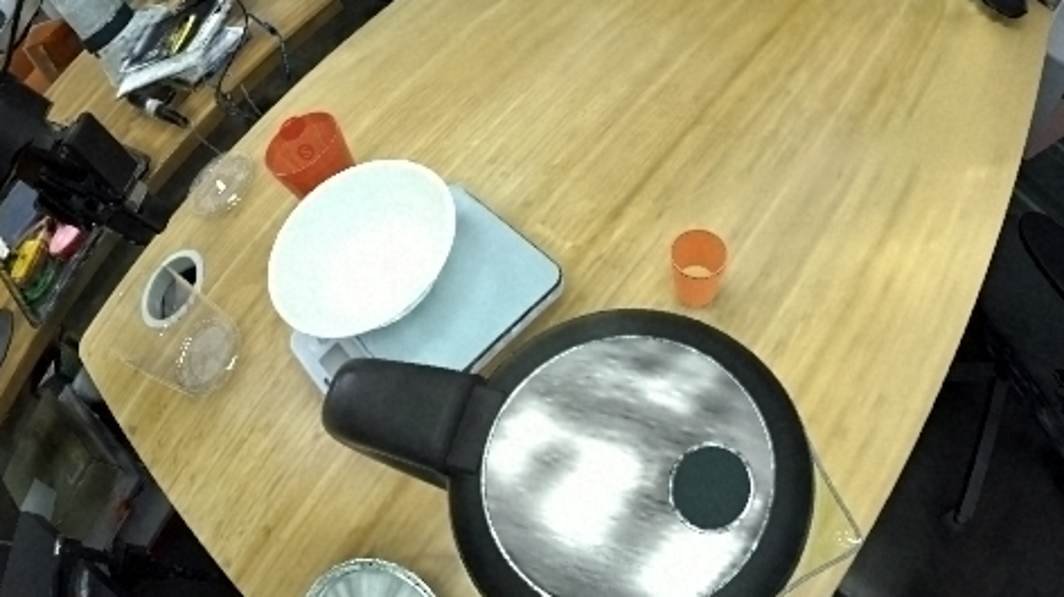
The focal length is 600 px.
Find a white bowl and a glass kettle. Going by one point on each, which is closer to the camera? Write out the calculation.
White bowl: pixel (341, 253), depth ≈ 46.7 cm
Glass kettle: pixel (612, 517), depth ≈ 16.8 cm
Depths: 16.8 < 46.7
Closer to the camera: glass kettle
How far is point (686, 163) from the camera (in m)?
0.494
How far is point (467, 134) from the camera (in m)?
0.539
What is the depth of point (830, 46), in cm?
53.3
